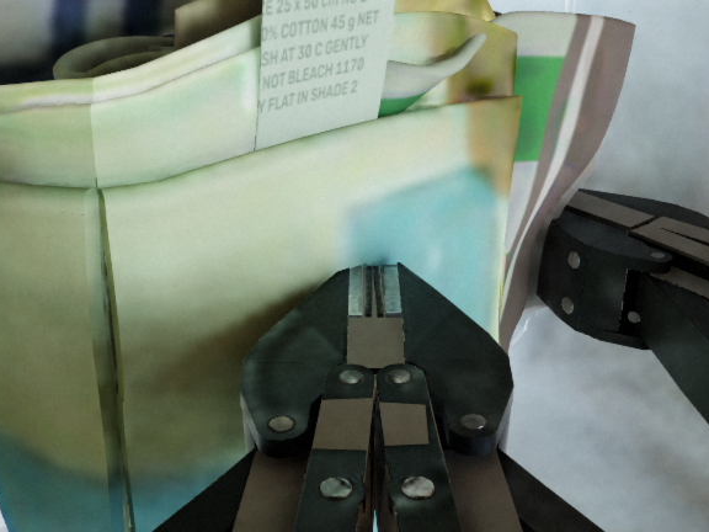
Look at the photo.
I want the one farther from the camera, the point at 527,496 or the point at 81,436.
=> point at 81,436
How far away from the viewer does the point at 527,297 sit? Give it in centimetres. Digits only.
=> 24.9
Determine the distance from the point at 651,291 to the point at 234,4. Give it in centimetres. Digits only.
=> 12.4
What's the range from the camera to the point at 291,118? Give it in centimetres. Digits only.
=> 15.0
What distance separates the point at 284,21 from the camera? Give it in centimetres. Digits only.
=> 14.1
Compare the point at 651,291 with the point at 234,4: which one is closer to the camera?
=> point at 234,4
